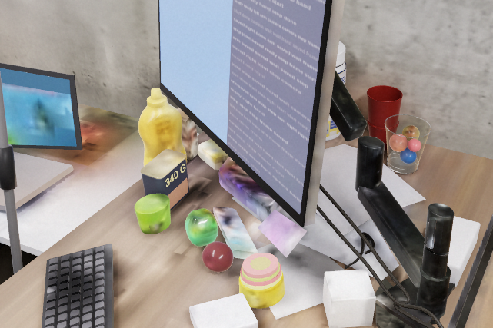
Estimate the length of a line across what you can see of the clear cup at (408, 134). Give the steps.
Actual size ≈ 12.9 cm
Edge pixels: (408, 114), (408, 173)
Apparent size = 173 - 114 = 59 px
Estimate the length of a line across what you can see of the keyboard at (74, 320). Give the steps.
Actual size ≈ 11.4 cm
Edge pixels: (42, 320), (113, 320)
Apparent size = 113 - 42 = 71 px
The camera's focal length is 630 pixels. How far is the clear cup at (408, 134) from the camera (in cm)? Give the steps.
Depth = focal length × actual size / apparent size = 630 × 12.9 / 59 = 137.7 cm
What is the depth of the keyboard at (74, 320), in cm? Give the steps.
Depth = focal length × actual size / apparent size = 630 × 11.4 / 71 = 101.2 cm
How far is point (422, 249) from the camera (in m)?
1.008
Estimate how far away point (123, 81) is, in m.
1.795
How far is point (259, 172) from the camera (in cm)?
110.3
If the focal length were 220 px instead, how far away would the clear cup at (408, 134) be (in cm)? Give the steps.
Depth = focal length × actual size / apparent size = 220 × 12.9 / 59 = 48.1 cm
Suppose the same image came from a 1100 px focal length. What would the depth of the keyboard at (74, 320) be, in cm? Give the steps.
Depth = focal length × actual size / apparent size = 1100 × 11.4 / 71 = 176.6 cm
